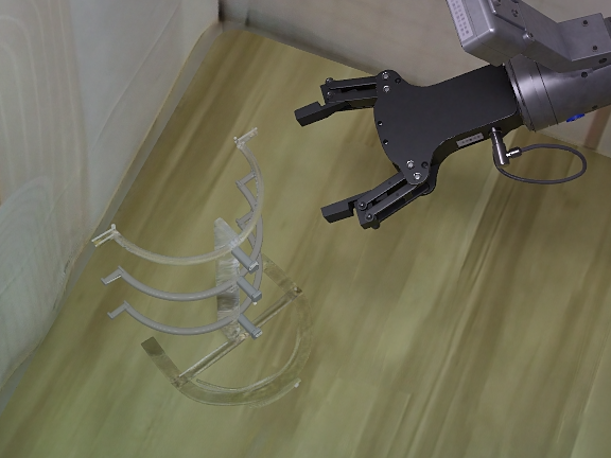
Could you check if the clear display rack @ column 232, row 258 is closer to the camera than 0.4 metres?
no

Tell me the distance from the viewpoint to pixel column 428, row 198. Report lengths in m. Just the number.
1.26

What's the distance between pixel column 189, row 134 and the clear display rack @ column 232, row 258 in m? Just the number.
0.27

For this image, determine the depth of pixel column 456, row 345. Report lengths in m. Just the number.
1.19

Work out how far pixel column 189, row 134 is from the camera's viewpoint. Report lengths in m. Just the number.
1.29

